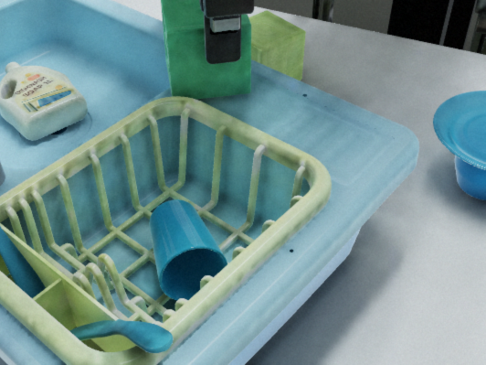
Could a parallel gripper set to 80mm close around the cream toy detergent bottle at 45,109?
=> yes
Can you estimate how far the light green dish rack at 46,317 is from the cream toy detergent bottle at 45,109?
=> ~236mm
Between the cream toy detergent bottle at 45,109 and the light green dish rack at 46,317, which is at greater depth?
=> the cream toy detergent bottle
